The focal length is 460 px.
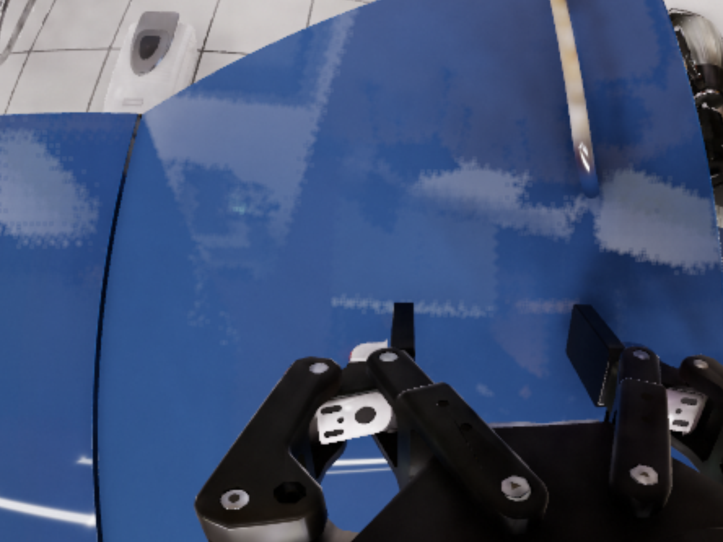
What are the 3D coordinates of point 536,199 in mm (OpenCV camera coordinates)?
(73, -31, 185)

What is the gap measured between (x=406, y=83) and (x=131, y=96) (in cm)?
64.4

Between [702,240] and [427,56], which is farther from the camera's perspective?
[427,56]

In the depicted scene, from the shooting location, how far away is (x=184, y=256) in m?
0.308

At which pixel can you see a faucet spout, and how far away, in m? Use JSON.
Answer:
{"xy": [28, 7], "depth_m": 0.686}

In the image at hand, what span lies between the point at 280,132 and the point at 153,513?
0.914 ft

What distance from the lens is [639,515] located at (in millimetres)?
63

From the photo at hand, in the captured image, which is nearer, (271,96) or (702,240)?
(702,240)

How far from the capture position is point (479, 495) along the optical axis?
0.227 ft

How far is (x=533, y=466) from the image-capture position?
8.1cm

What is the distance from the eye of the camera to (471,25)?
223 mm

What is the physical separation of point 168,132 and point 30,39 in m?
0.798

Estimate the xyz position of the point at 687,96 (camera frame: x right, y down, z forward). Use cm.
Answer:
(13.7, -8.0, 15.5)

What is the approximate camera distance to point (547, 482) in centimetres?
7.6

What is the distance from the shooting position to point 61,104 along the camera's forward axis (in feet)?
2.456

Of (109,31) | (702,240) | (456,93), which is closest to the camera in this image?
(702,240)

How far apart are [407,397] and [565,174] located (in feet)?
0.434

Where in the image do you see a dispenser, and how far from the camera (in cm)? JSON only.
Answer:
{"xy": [158, 30], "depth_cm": 70.1}

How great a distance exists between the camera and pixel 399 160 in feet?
0.744
